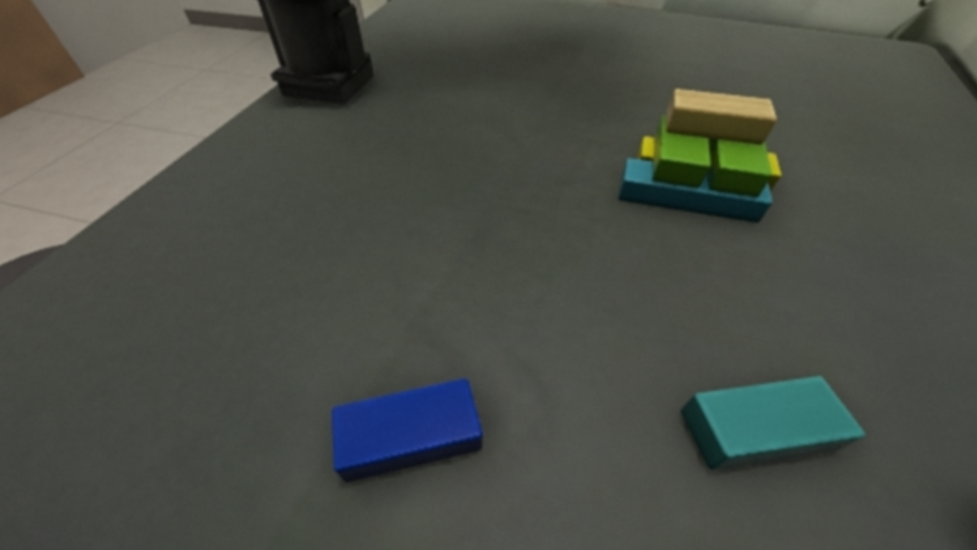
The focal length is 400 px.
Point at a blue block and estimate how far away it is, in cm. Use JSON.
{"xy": [422, 411], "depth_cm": 15.7}
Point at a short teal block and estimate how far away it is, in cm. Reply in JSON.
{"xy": [728, 417], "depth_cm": 15.4}
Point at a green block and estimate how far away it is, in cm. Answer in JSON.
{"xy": [690, 166], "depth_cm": 23.3}
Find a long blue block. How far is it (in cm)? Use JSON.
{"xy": [749, 210], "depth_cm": 24.2}
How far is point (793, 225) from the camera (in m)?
0.25
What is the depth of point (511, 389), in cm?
18.0
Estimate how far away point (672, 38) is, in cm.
43.0
